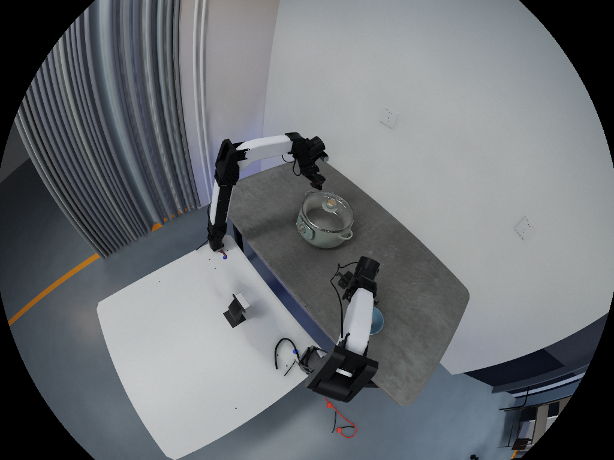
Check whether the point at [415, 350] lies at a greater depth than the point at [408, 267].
nope
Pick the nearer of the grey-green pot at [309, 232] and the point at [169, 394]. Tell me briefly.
The point at [169, 394] is nearer.
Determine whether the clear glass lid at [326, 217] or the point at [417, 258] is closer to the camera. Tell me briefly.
The closer one is the clear glass lid at [326, 217].
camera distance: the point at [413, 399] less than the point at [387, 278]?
yep
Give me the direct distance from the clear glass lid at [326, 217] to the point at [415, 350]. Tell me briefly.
Around 0.696 m.
